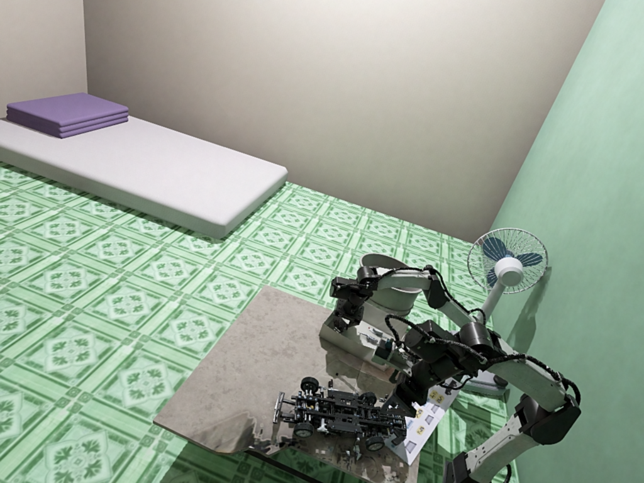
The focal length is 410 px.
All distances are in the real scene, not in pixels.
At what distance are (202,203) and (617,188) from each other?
1954 mm

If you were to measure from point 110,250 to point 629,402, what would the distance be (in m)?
2.10

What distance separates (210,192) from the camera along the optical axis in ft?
8.16

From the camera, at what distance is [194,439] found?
1.05 metres

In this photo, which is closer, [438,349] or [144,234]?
[438,349]

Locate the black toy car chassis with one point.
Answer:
(310, 412)

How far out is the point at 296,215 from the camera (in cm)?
279.9

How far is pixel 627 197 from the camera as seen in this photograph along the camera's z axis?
1.39m

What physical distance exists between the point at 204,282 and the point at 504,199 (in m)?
2.12

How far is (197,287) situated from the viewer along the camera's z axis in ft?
6.31

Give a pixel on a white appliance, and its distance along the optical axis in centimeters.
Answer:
[507, 273], 171.4 centimeters

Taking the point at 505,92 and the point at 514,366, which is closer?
the point at 514,366

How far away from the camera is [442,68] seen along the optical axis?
262.6cm

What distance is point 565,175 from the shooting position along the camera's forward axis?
78.02 inches

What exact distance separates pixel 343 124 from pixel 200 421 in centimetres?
233.0

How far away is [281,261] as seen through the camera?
227.2cm

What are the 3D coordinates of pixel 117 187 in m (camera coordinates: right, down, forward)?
(-1.157, -0.305, 2.314)

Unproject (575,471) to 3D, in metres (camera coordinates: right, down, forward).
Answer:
(0.728, 0.663, 1.174)
